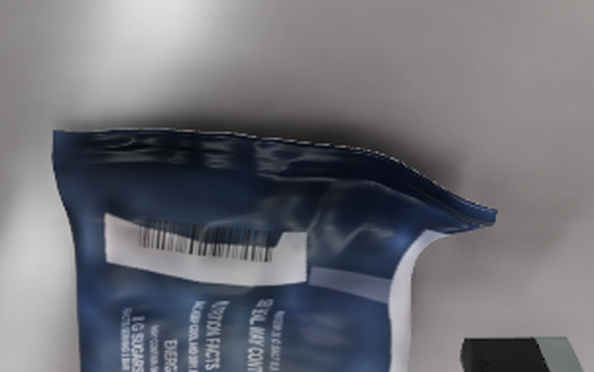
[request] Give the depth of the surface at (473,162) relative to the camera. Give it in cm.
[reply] 18.0
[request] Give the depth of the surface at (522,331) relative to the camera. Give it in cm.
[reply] 19.8
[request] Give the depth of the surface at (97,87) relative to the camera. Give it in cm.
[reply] 16.9
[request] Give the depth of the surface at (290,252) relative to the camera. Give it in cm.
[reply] 17.0
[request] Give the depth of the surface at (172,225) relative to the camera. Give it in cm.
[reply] 16.7
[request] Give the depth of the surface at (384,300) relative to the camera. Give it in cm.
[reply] 17.5
